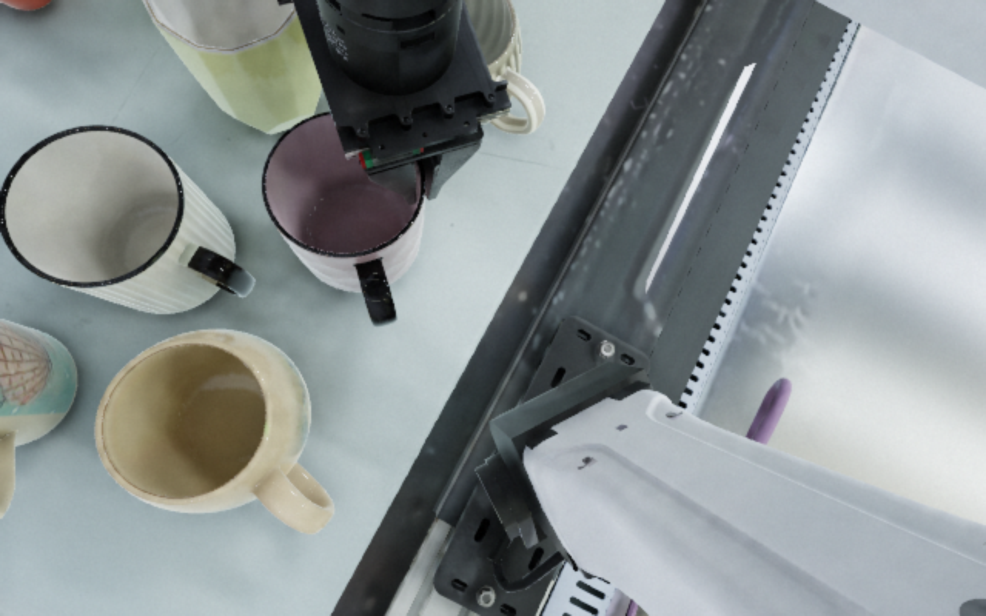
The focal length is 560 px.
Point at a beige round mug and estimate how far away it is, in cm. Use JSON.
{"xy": [224, 399], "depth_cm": 36.4}
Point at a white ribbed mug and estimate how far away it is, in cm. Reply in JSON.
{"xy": [97, 205], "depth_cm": 35.1}
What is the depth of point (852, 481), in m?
0.121
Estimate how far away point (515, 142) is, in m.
0.430
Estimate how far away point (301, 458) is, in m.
0.370
